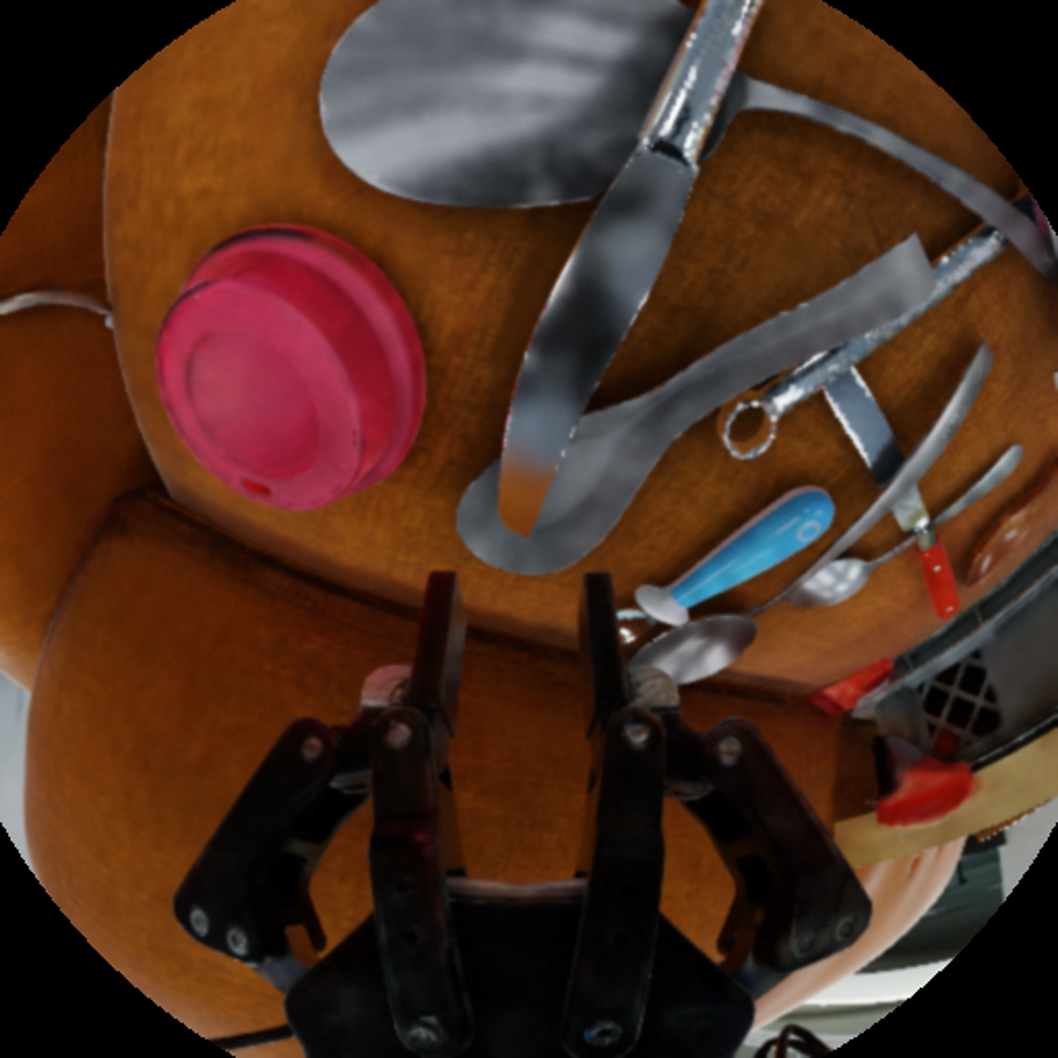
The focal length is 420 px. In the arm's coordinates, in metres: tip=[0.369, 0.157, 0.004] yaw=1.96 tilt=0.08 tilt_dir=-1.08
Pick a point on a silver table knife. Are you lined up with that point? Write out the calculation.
Silver table knife: pixel (643, 199)
Where the gripper would land: (526, 528)
Offset right in the image ≈ 0.024 m
Offset up in the image ≈ 0.095 m
Image right, in the arm's axes = (cos(yaw), sin(yaw)) = (cos(1.96), sin(1.96)) = (-0.379, 0.925)
Image up, in the arm's axes = (-sin(yaw), cos(yaw)) = (-0.925, -0.379)
Move = offset right * image right + offset up * image up = 0.024 * (-0.379, 0.925) + 0.095 * (-0.925, -0.379) = (-0.097, -0.014) m
Goal = tip + move = (0.369, 0.157) + (-0.097, -0.014) = (0.272, 0.143) m
Distance to move = sqrt((-0.097)^2 + (-0.014)^2) = 0.098 m
Lined up (within 0.02 m)? 0.098 >= 0.02, so no
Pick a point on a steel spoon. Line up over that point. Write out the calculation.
Steel spoon: pixel (637, 430)
Where the gripper would land: (526, 528)
Offset right in the image ≈ 0.032 m
Offset up in the image ≈ 0.031 m
Image right, in the arm's axes = (cos(yaw), sin(yaw)) = (cos(1.96), sin(1.96)) = (-0.379, 0.925)
Image up, in the arm's axes = (-sin(yaw), cos(yaw)) = (-0.925, -0.379)
Move = offset right * image right + offset up * image up = 0.032 * (-0.379, 0.925) + 0.031 * (-0.925, -0.379) = (-0.041, 0.018) m
Goal = tip + move = (0.369, 0.157) + (-0.041, 0.018) = (0.328, 0.175) m
Distance to move = sqrt((-0.041)^2 + 0.018^2) = 0.045 m
Lined up before the move (within 0.02 m)? 0.045 >= 0.02, so no
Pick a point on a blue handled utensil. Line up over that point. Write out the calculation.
Blue handled utensil: pixel (806, 519)
Where the gripper would land: (526, 528)
Offset right in the image ≈ 0.094 m
Offset up in the image ≈ 0.011 m
Image right, in the arm's axes = (cos(yaw), sin(yaw)) = (cos(1.96), sin(1.96)) = (-0.379, 0.925)
Image up, in the arm's axes = (-sin(yaw), cos(yaw)) = (-0.925, -0.379)
Move = offset right * image right + offset up * image up = 0.094 * (-0.379, 0.925) + 0.011 * (-0.925, -0.379) = (-0.046, 0.083) m
Goal = tip + move = (0.369, 0.157) + (-0.046, 0.083) = (0.323, 0.240) m
Distance to move = sqrt((-0.046)^2 + 0.083^2) = 0.095 m
Lined up before the move (within 0.02 m)? 0.095 >= 0.02, so no
